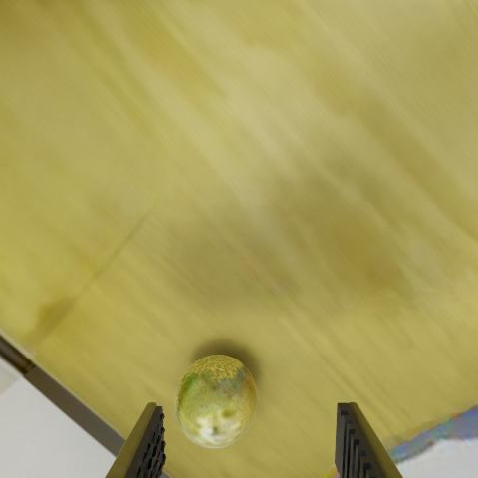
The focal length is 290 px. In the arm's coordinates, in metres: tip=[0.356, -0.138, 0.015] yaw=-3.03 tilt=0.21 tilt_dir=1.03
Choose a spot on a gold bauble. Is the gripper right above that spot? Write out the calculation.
Gold bauble: pixel (201, 402)
Spot straight below the gripper: (267, 310)
Gap right in the image ≈ -0.032 m
Gap up in the image ≈ -0.033 m
Image right, in the arm's axes = (cos(yaw), sin(yaw)) = (cos(-3.03), sin(-3.03)) = (-0.994, -0.111)
Image up, in the arm's axes = (-sin(yaw), cos(yaw)) = (0.111, -0.994)
Move = gap right × image right + gap up × image up = -0.032 × (-0.994, -0.111) + (-0.033) × (0.111, -0.994) = (0.028, 0.036) m
Target = tip + move = (0.356, -0.138) + (0.028, 0.036) = (0.384, -0.102) m
Length of the move = √(0.028² + 0.036²) = 0.046 m
Lined up (within 0.02 m)? 0.046 ≥ 0.02, so no
